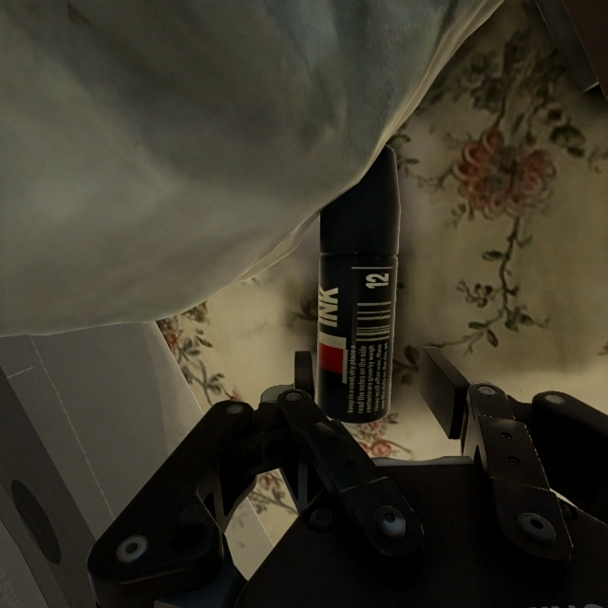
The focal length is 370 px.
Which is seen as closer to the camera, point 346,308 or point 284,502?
point 346,308

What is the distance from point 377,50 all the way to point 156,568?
0.374ft

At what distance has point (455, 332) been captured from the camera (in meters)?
0.171

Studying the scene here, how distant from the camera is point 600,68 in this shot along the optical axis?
0.407ft

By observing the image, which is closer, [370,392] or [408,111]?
[408,111]

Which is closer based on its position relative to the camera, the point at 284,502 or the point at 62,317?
the point at 62,317

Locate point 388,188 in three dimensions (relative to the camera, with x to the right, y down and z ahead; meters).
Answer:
(0.033, -0.046, 0.149)

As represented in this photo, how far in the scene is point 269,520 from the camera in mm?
227

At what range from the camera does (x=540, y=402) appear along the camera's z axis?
115mm

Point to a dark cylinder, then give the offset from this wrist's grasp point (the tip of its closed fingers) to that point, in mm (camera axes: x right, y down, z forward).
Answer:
(364, 320), offset (-2, -22, -16)

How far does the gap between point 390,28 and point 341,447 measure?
10.0 centimetres

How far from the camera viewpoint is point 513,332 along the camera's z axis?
163 mm

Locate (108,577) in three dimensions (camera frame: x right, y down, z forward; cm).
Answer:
(-3.4, 4.8, 6.5)

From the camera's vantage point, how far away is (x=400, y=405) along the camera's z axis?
184 mm

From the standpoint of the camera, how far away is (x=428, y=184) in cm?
16.3

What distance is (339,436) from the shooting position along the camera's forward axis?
94 millimetres

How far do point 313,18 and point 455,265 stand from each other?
124mm

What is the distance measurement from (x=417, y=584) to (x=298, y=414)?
5.3 cm
